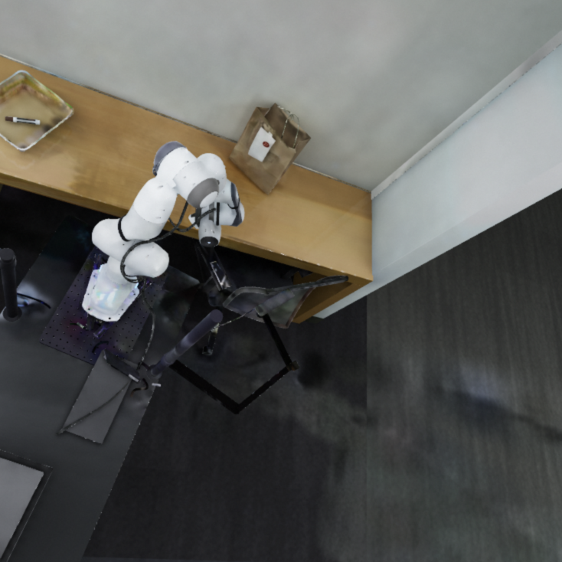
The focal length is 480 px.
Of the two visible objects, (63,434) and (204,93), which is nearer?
(63,434)

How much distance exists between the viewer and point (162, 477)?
2.40 m

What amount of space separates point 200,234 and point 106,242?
1.302 ft

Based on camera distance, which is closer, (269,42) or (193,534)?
(269,42)

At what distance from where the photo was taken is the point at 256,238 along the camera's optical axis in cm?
216.2

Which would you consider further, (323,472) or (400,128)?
(323,472)

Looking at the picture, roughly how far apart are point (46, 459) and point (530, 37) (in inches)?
86.99

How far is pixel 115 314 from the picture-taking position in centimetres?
177.4

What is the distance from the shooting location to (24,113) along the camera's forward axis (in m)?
1.89

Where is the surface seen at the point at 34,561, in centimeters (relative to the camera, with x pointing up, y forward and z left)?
(-85.9, 146.9, 75.6)

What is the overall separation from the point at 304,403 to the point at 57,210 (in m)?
1.80

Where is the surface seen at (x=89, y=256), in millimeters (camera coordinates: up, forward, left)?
(94, 1858, 746)

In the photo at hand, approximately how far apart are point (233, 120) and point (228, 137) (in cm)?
12.0

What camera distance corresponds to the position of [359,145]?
2266 millimetres

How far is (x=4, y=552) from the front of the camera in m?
1.37

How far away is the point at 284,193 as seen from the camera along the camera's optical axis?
7.621 ft

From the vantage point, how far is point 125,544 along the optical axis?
2228 millimetres
